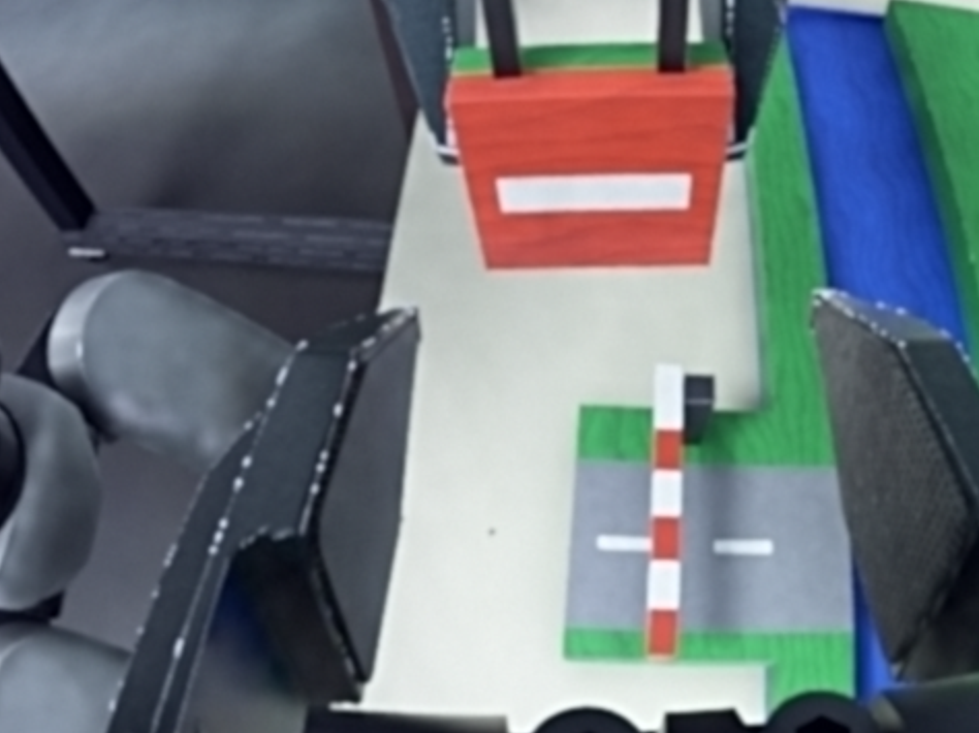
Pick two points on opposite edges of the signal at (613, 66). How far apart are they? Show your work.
True size ≈ 3.8 cm
Edge pixels: (452, 66), (728, 66)
Size in the image = 728 − 452 = 276 px
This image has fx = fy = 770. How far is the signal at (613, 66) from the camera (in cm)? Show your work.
Distance = focal length × true size ÷ size in the image = 770 × 3.8 ÷ 276 = 10.6 cm
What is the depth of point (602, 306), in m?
0.334
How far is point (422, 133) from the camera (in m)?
0.391
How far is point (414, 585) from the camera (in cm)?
27.6
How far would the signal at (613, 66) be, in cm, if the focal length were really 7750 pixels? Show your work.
Distance = focal length × true size ÷ size in the image = 7750 × 3.8 ÷ 276 = 106.7 cm
